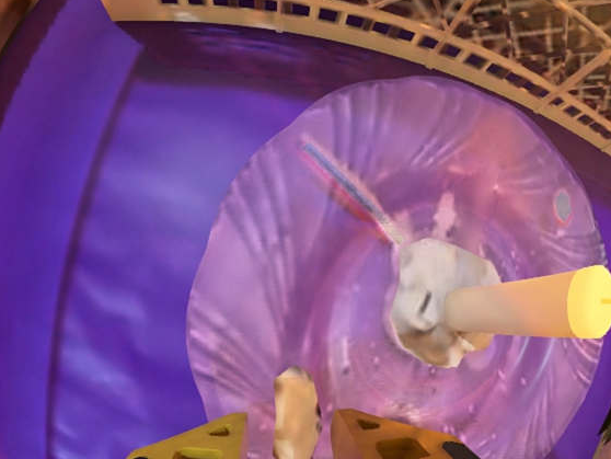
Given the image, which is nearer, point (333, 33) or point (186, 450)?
point (186, 450)

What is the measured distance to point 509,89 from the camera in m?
0.140

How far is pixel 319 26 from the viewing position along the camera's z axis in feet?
0.423

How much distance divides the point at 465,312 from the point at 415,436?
0.152 feet

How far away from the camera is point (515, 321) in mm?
75

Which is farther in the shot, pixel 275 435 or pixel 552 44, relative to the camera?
pixel 552 44

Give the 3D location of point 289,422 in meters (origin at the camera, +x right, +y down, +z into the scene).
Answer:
(-0.003, 0.061, 0.090)

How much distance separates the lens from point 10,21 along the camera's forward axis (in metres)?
0.108

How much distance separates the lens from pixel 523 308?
72mm

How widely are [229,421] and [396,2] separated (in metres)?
0.176

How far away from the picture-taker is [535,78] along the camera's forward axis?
0.408 ft

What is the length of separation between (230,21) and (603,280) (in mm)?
172

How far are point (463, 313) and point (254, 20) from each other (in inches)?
5.93

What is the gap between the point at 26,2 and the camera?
0.114m

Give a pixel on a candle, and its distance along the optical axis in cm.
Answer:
(450, 293), 11.5 cm

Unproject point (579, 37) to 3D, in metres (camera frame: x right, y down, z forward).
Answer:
(0.143, -0.091, 0.101)

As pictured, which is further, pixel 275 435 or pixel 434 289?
pixel 434 289

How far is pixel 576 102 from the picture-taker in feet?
0.418
